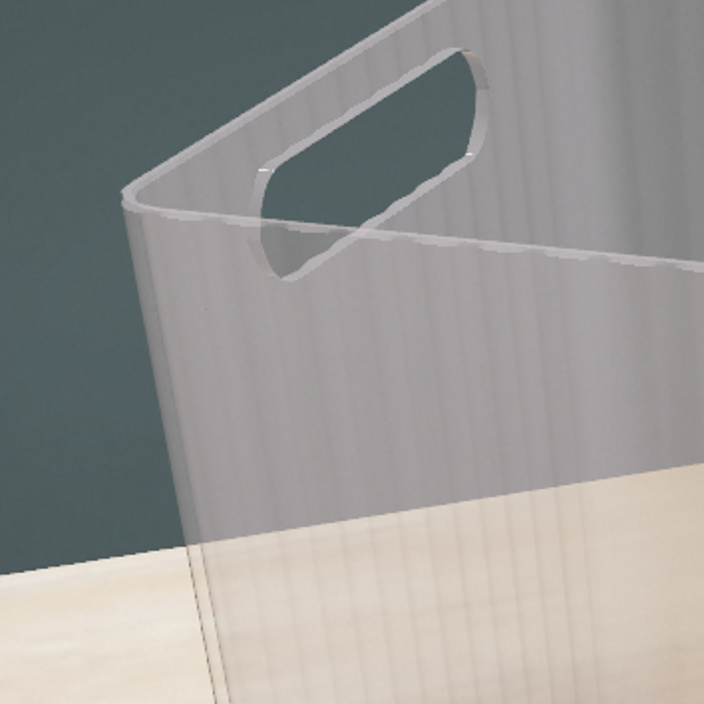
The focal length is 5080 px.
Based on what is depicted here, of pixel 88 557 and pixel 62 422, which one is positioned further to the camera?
pixel 62 422

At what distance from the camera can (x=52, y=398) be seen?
238.4cm

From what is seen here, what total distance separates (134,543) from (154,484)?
6.6 centimetres

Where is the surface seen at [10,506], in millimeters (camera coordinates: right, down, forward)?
(-152, 69, 2267)

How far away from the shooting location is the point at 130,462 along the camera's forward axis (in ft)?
7.58

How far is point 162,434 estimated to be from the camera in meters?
2.34

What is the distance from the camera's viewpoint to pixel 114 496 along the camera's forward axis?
2274 mm

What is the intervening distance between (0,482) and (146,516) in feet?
0.26

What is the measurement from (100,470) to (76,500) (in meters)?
0.04

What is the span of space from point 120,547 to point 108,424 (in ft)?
0.47

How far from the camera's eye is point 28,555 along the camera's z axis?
221.5cm

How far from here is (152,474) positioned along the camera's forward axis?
229.5 centimetres

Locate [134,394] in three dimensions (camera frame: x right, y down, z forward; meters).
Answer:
(-0.102, 0.020, 2.385)

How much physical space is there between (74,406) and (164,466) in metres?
0.09

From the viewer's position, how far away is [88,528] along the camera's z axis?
7.354 feet

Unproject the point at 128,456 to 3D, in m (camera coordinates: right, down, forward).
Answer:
(-0.102, 0.047, 2.316)

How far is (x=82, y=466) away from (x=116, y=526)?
71mm

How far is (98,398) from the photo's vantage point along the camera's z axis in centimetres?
238.2

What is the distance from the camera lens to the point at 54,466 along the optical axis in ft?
7.57
